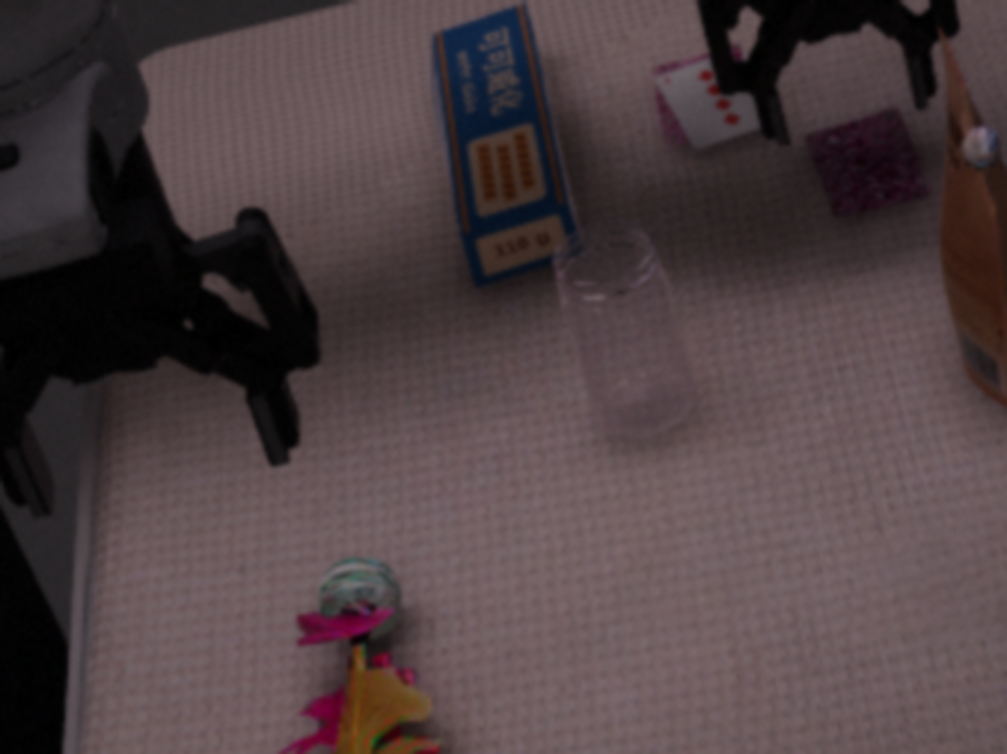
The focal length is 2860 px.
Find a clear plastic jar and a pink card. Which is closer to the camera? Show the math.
Clear plastic jar: at (631, 345), depth ≈ 146.2 cm
Pink card: at (845, 164), depth ≈ 164.6 cm
Depths: 146.2 < 164.6
Closer to the camera: clear plastic jar
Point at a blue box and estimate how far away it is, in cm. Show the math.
Pixel: (488, 51)
Endpoints: (442, 158), (557, 132)
Size in the image = √((557 − 442)² + (158 − 132)²) = 118 px
Physical size ≈ 7.3 cm
Depth = focal length × physical size ÷ size in the image = 2860 × 7.3 ÷ 118 = 176.9 cm
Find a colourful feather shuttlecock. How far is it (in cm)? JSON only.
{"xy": [346, 601], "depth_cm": 141.8}
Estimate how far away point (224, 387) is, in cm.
161.6
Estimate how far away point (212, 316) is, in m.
1.042
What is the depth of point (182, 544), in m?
1.522
